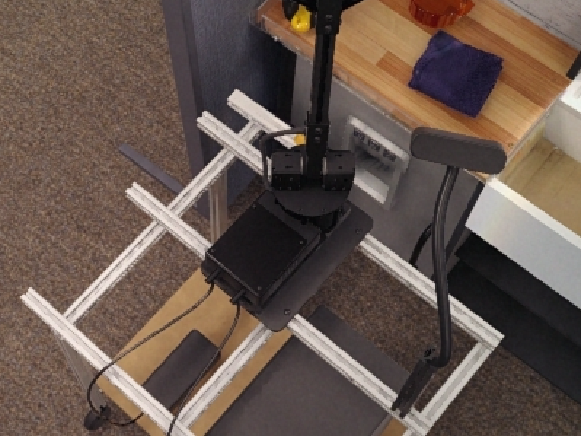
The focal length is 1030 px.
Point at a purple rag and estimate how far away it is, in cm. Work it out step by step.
Location: (457, 85)
Edge pixels: (420, 55), (491, 91)
Span in the image = sqrt((491 - 420)**2 + (91 - 55)**2) = 80 px
Actual span ~ 10.8 cm
Distance = focal length * actual span / span in the image = 1030 * 10.8 / 80 = 139.1 cm
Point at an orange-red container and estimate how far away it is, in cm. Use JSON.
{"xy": [437, 2], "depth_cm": 148.8}
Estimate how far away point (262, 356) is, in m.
1.646
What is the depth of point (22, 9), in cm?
218.4
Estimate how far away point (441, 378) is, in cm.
178.1
